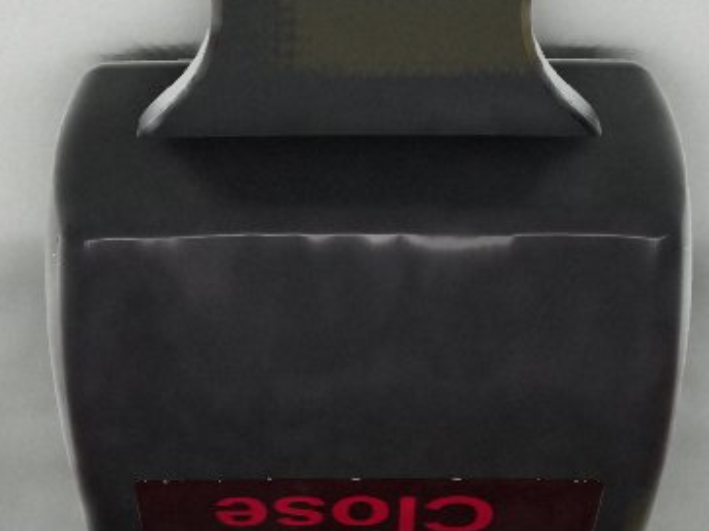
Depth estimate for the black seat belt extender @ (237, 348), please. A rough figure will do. Somewhere near 9 cm.
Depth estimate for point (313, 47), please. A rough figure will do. Somewhere near 9 cm.
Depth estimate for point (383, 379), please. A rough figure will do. Somewhere near 9 cm.
